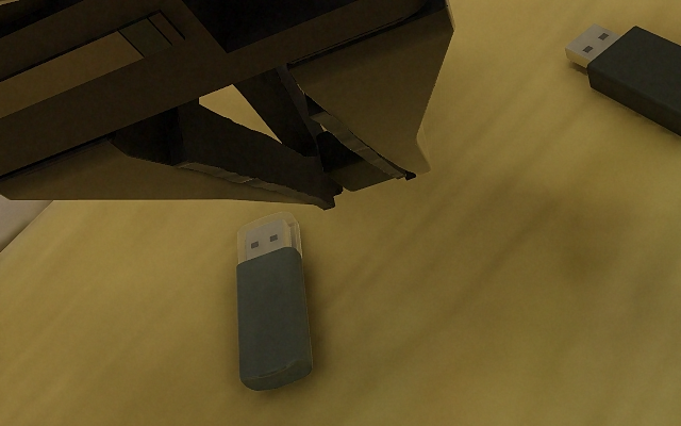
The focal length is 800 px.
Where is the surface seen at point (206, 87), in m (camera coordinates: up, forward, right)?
(0.015, 0.097, -0.016)

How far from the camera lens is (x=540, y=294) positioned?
0.192 metres

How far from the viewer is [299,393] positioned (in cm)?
20.1

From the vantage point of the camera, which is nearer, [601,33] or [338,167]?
[338,167]

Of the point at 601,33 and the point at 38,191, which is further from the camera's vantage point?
the point at 601,33

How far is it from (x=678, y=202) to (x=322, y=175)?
8.9cm

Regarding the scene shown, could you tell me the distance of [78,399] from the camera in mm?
229

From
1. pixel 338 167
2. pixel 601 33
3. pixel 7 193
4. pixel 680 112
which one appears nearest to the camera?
pixel 7 193

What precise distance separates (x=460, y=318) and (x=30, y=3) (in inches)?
5.37

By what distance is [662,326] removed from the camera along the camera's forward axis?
0.575 feet

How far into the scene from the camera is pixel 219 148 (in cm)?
12.6

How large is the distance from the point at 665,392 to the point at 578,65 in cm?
10.5

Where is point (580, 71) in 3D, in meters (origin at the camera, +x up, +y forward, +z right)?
(0.041, 0.231, 0.070)

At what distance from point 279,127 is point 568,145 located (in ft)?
0.292

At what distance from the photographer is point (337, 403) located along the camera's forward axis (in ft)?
0.640

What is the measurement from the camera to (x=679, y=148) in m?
0.202

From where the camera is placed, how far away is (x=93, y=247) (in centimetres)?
26.8
